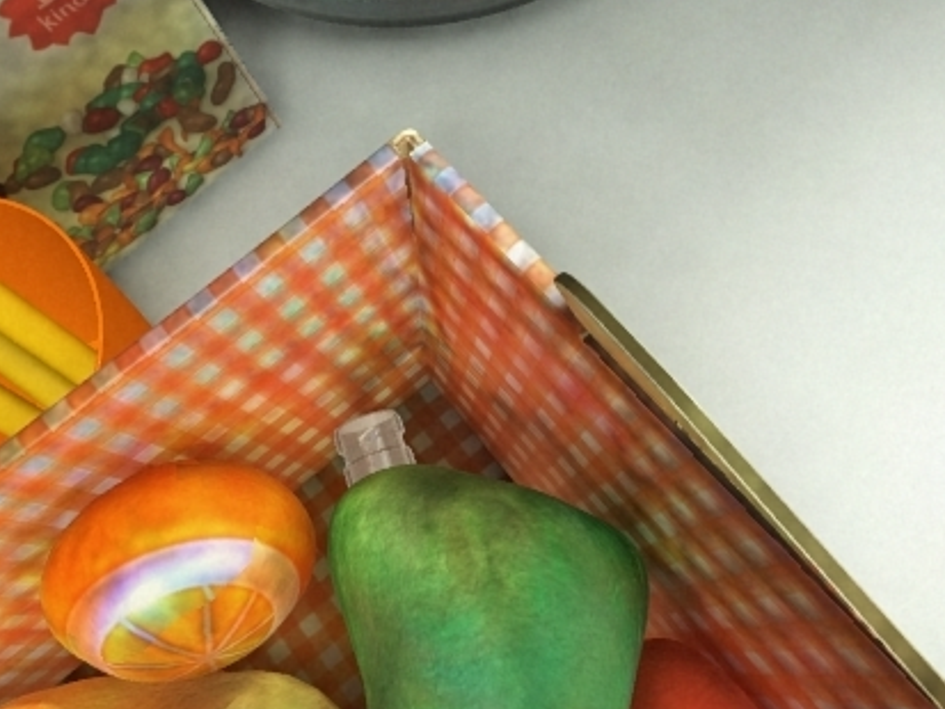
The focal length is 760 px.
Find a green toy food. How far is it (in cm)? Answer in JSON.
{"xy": [548, 643], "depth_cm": 13.1}
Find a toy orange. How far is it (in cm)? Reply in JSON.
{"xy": [220, 593], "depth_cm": 14.7}
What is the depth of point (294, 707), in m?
0.16
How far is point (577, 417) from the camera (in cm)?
15.3
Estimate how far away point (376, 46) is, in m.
0.27
